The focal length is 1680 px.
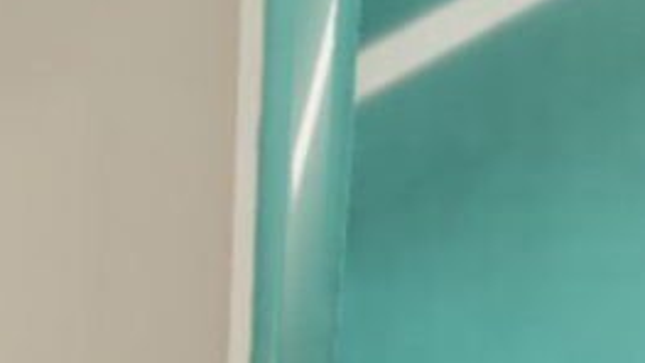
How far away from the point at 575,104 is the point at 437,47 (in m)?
0.015

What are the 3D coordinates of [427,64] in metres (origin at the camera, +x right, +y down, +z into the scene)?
(0.010, -0.011, 0.168)

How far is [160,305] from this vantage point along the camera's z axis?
0.177 metres

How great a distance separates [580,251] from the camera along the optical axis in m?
0.177

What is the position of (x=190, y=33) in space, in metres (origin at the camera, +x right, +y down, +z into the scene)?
(-0.013, -0.015, 0.165)

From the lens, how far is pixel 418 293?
0.177 m

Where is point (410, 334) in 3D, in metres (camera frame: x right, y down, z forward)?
(0.009, 0.016, 0.179)

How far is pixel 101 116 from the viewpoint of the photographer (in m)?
0.168

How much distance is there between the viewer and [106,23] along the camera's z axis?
0.164m

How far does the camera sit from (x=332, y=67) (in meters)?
0.068

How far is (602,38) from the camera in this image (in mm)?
169

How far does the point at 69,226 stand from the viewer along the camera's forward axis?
6.76 inches

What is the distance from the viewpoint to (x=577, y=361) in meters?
0.183
